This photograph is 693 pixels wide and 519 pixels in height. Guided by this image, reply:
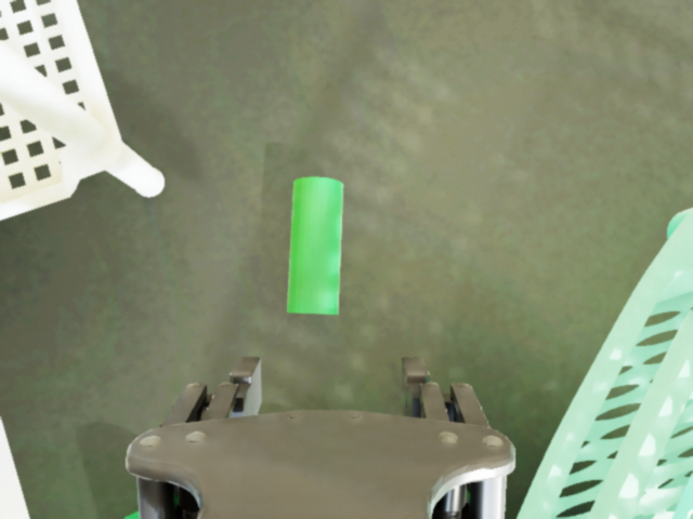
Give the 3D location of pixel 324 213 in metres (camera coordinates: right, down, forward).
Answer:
(-0.013, -0.027, 0.280)

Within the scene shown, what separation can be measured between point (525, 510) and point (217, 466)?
19.9 cm

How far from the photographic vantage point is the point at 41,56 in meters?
0.27

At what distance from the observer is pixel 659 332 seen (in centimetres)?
30.9

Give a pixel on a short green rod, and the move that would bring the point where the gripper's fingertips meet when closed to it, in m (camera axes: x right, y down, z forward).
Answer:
[321,294], offset (-0.009, -0.026, 0.092)

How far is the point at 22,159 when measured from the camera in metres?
0.27

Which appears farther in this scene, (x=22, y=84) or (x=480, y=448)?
(x=22, y=84)

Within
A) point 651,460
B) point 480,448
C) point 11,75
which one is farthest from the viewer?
point 651,460

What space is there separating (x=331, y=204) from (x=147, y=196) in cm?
11.9

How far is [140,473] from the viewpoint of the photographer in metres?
0.10

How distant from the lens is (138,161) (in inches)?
10.55

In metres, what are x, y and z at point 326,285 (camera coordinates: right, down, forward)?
(-0.011, 0.015, 0.277)

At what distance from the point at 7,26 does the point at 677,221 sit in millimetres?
398

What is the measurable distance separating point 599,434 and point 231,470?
0.904 feet

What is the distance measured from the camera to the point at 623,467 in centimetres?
19.6

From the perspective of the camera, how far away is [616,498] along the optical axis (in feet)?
0.63

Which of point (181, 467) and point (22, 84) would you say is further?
point (22, 84)

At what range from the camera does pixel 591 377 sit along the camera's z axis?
0.25 meters
